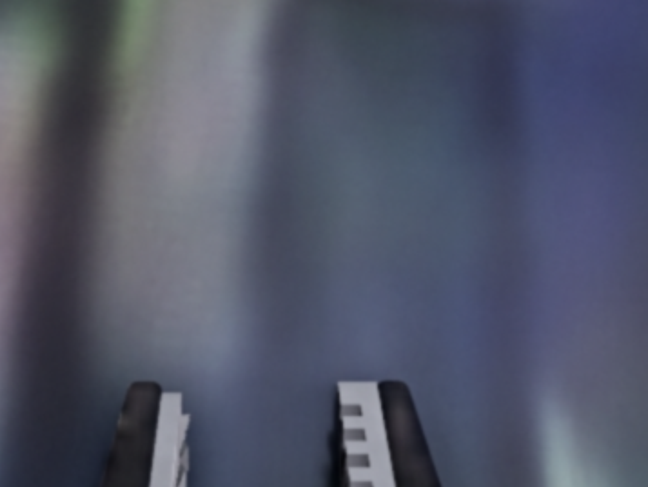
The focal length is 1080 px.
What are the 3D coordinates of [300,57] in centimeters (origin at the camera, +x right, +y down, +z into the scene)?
(-0.3, -2.2, 12.8)

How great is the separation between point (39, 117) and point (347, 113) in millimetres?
35

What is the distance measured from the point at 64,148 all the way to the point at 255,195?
0.87 inches

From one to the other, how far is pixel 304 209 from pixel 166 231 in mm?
15

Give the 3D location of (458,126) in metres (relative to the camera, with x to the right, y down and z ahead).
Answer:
(0.016, -0.014, 0.128)

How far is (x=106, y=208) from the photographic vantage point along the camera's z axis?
0.12 metres

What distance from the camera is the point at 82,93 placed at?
4.88 inches

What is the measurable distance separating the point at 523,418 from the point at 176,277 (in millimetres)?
40

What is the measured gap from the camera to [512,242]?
0.12 meters

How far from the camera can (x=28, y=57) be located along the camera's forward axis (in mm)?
125

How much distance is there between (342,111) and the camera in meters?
0.13

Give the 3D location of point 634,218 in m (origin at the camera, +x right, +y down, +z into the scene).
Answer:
(0.035, -0.003, 0.126)

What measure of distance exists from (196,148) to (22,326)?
2.8cm

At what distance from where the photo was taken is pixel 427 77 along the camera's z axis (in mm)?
131

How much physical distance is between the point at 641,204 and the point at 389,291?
0.104 ft

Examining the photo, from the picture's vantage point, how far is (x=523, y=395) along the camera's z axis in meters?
0.12

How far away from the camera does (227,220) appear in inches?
4.70

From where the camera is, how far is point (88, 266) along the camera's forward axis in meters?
0.12
